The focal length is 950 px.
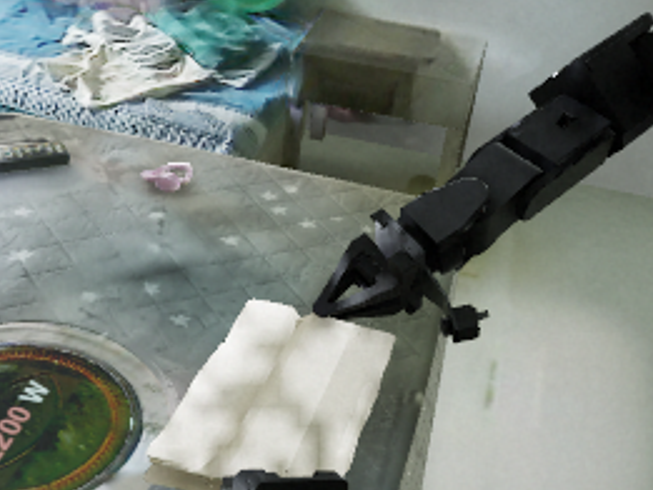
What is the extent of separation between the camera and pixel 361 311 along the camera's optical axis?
0.896 m

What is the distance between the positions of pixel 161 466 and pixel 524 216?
1.456 feet

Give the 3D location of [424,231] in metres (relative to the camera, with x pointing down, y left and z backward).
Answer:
(-0.011, -0.089, -0.895)

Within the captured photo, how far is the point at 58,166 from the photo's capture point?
1.223 m

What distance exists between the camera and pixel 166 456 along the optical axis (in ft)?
2.206

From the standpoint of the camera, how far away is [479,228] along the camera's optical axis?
3.008ft

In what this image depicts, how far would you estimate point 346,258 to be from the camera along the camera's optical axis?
35.45 inches

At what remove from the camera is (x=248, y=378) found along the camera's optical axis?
777 mm

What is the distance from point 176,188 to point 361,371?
0.469 meters

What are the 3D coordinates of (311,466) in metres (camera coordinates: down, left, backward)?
(0.165, 0.011, -0.698)

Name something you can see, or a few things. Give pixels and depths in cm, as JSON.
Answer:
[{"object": "black remote control", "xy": [58, 151], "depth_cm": 121.9}, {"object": "cream folded cloth", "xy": [288, 418], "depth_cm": 74.2}]

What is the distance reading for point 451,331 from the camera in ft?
2.857

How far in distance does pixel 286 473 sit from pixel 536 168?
0.423 metres

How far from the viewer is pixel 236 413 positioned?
2.422 ft
